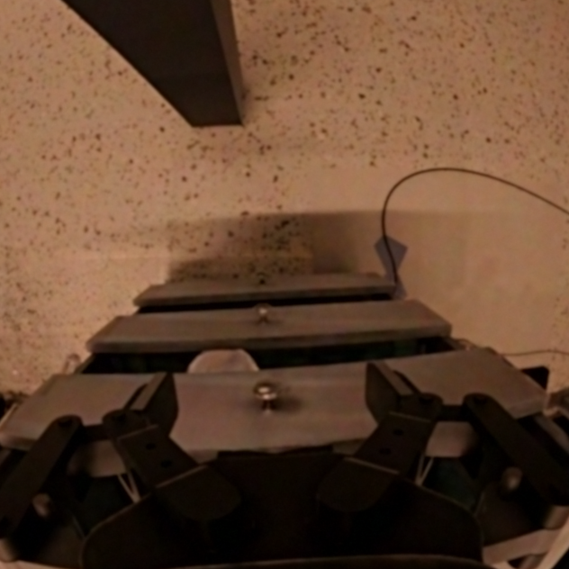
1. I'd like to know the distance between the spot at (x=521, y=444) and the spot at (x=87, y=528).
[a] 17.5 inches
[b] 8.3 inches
a
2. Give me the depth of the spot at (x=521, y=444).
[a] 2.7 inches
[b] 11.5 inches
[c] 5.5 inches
a
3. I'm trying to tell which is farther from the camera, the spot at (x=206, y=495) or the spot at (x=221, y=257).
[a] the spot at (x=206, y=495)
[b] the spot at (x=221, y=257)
b
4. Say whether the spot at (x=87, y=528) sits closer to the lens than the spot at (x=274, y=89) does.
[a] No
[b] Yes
b
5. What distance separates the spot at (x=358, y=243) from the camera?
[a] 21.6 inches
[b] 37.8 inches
b
